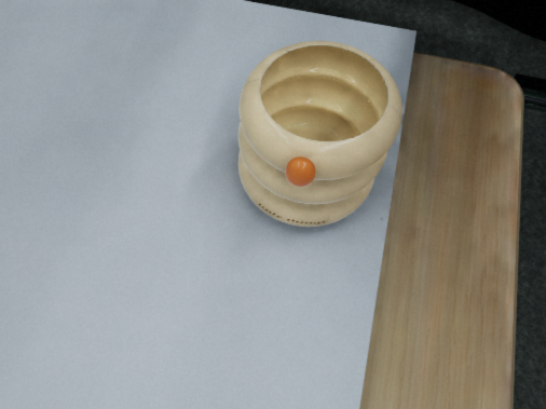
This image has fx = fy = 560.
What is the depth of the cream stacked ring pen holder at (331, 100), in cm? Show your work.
Physical size ≈ 12.8 cm
Edges: (320, 41), (320, 225)
Size in pixels = 225 - 41 = 184 px
Distance = focal length * physical size / size in pixels = 560 * 12.8 / 184 = 39.0 cm
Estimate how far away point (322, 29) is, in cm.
51.2
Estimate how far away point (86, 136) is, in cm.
46.3
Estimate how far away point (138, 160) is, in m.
0.450
